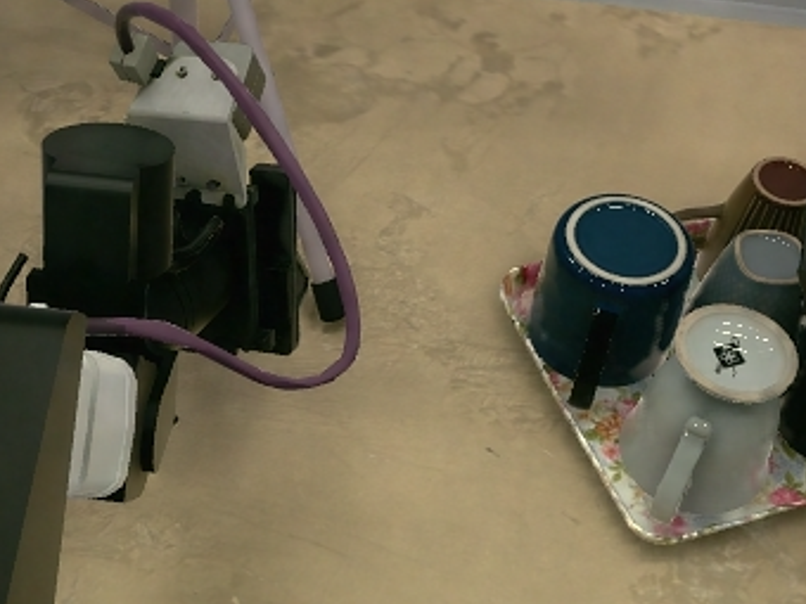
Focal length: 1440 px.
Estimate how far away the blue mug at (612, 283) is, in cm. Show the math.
True size ≈ 13.3 cm
Edge pixels: (573, 408), (640, 197)
Size in pixels = √((640 - 573)² + (408 - 197)²) = 221 px
Distance = focal length × true size / size in pixels = 1440 × 13.3 / 221 = 86.7 cm
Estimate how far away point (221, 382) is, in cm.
87.3
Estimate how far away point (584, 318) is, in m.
0.836
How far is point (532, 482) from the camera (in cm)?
83.6
